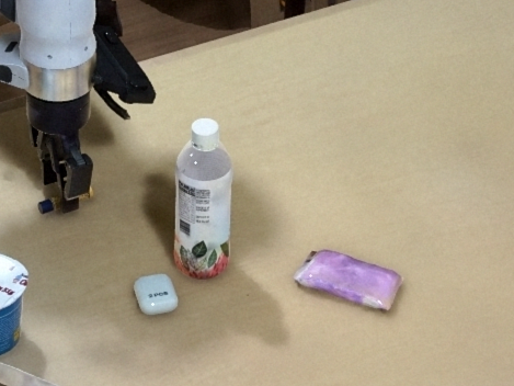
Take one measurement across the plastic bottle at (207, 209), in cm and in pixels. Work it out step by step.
Actual span ≈ 6.2 cm
Edge pixels: (175, 209), (230, 210)
Span in pixels = √((230 − 175)² + (210 − 209)²) = 55 px
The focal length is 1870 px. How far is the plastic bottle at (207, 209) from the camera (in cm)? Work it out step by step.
Distance = focal length × actual span / span in pixels = 1870 × 6.2 / 55 = 210.8 cm
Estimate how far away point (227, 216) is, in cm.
214.5
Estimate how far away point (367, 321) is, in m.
2.142
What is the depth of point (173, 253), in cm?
222.3
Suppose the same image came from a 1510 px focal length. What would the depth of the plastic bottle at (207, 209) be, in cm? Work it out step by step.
Distance = focal length × actual span / span in pixels = 1510 × 6.2 / 55 = 170.2 cm
